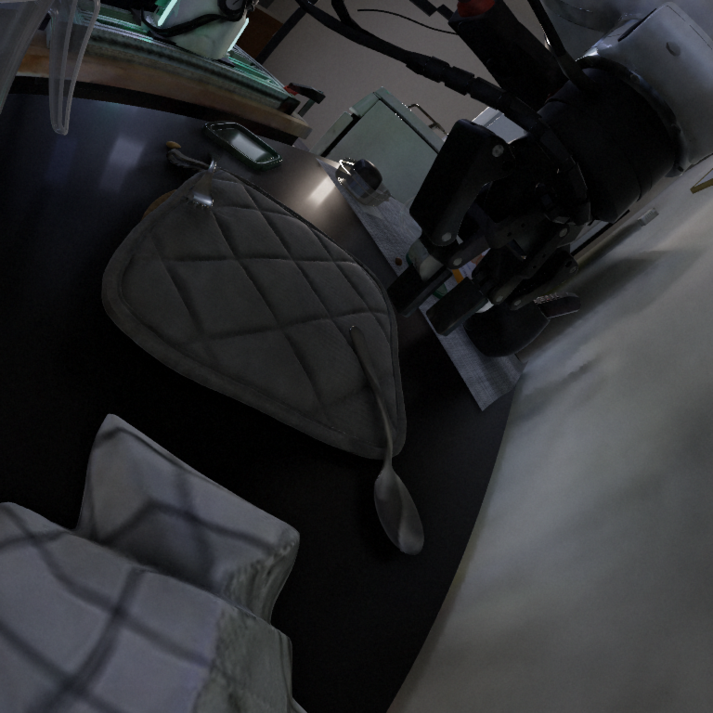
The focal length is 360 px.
estimated 3D distance, the silver fork at column 204, row 184 to the point at column 261, row 132 = 50.8 cm
nearer item, the grey pot holder at column 286, row 313 vs the point at column 485, row 213 = the point at column 485, row 213
the silver spoon at column 391, row 503 depth (from camera) = 20.7 cm
depth at the point at column 165, row 269 = 16.2 cm
the silver fork at column 204, row 184 camera distance = 22.4 cm
lens-to-point at column 261, row 132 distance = 60.7 cm
the point at column 65, row 509 range from camera = 9.1 cm
